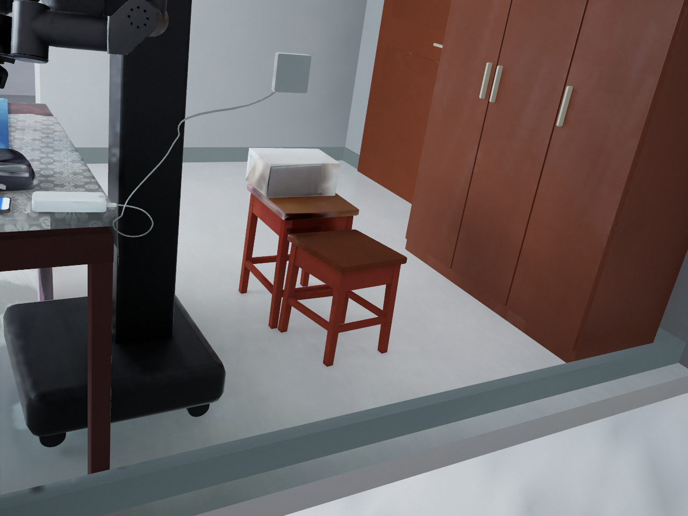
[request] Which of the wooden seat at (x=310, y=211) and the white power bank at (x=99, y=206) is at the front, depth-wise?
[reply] white power bank
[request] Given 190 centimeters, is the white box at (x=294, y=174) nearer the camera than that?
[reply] No
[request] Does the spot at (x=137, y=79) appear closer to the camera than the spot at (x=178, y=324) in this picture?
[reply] Yes
